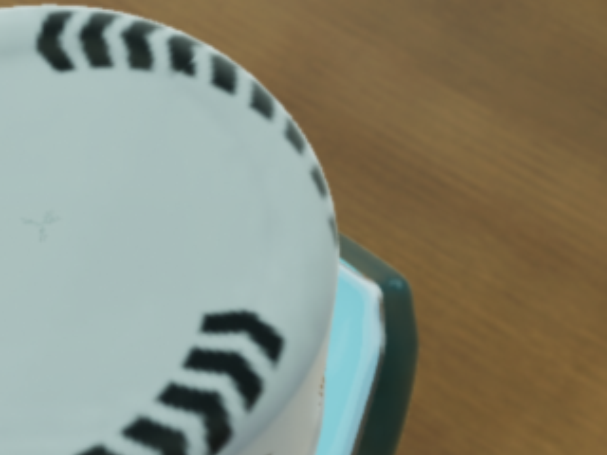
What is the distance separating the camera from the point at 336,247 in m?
0.07

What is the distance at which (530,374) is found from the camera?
26.7 centimetres

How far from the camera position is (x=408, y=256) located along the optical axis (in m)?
0.28

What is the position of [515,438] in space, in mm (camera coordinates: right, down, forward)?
(38, 38, 260)

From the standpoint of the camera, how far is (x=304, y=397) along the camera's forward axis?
2.88 inches

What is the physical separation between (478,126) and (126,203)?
0.23m

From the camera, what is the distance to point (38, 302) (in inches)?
2.76

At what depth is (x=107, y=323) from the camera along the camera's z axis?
7.0 centimetres

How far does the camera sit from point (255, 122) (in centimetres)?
7.7

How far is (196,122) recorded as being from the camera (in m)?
0.08

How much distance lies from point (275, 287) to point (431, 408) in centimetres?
19.4

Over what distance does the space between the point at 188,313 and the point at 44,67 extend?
0.02 meters

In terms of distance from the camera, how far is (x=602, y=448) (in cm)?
26.1

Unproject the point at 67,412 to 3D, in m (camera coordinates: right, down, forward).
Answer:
(-0.011, 0.009, 0.067)

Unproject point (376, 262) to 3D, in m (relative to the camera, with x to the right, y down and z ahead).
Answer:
(0.006, 0.003, 0.128)

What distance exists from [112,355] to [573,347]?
0.694 ft
